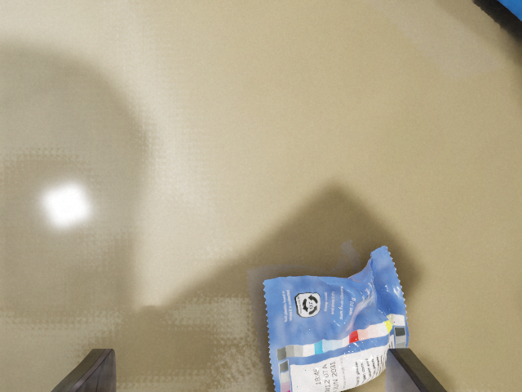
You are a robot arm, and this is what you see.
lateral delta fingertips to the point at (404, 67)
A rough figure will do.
The side-to-side move that centers the gripper on the point at (404, 67) is 0.08 meters to the right.
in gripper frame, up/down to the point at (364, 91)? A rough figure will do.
The up/down move of the end effector in its own frame that lines it up with the point at (364, 91) is 0.11 meters up.
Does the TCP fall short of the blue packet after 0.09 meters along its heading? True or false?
False.
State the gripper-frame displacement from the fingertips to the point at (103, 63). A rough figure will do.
To land the fingertips on the point at (103, 63), translate the gripper 0.07 meters to the left, 0.12 meters up and 0.06 meters forward.
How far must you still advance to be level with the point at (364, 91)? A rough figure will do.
To be level with the point at (364, 91), the gripper must still advance 0.09 meters.
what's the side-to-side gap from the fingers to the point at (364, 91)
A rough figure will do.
To be in line with the point at (364, 91), the fingertips should slide 0.06 meters to the right.
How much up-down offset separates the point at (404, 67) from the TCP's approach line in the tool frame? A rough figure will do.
From the hand camera's perspective, the point at (404, 67) is offset from the gripper centerline by 0.13 meters up.
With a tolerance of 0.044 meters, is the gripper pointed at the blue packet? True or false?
True.
